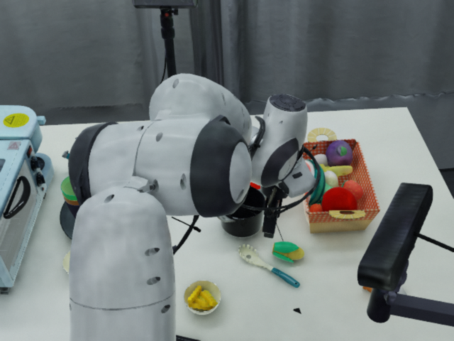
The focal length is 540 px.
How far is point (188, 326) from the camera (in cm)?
117.7
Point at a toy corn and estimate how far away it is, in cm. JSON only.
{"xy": [288, 255], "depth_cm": 127.6}
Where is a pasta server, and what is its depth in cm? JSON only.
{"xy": [245, 251], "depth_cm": 131.3}
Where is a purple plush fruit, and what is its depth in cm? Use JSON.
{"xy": [342, 156], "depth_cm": 141.2}
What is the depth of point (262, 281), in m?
1.258
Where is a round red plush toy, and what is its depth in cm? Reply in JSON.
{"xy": [344, 202], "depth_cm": 128.7}
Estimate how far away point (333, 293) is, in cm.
123.2
